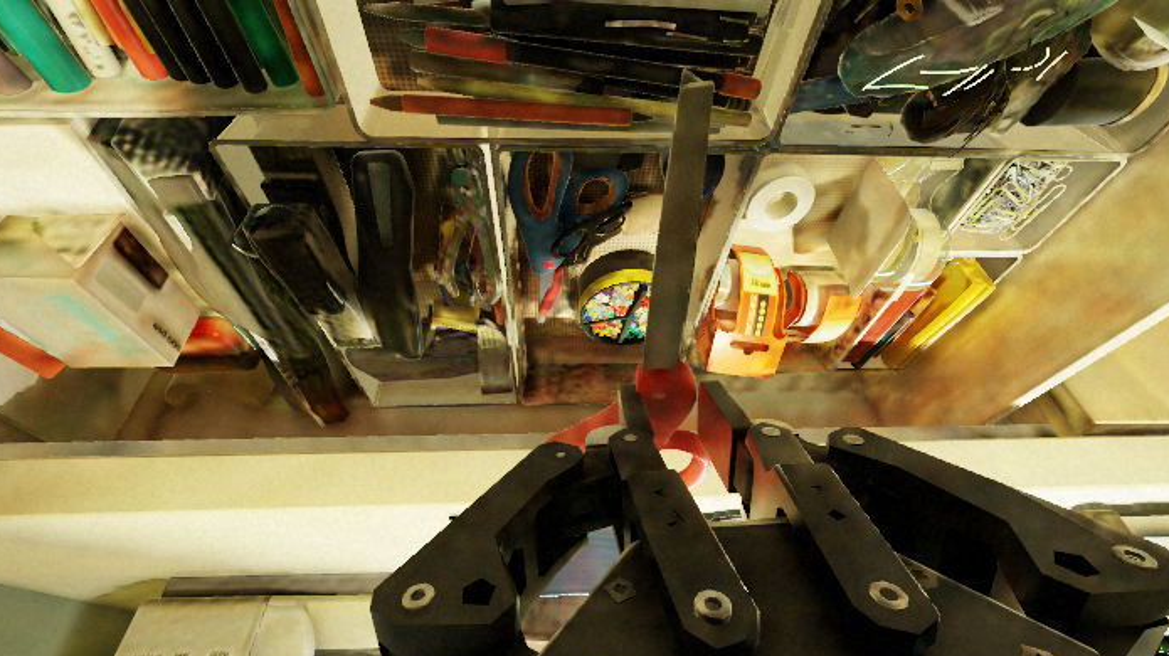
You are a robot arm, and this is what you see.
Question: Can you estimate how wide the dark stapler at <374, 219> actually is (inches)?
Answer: 1.5

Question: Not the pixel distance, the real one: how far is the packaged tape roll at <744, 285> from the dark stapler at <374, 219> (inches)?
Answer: 10.7

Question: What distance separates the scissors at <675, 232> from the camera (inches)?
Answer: 4.0

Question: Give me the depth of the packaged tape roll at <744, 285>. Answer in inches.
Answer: 14.4

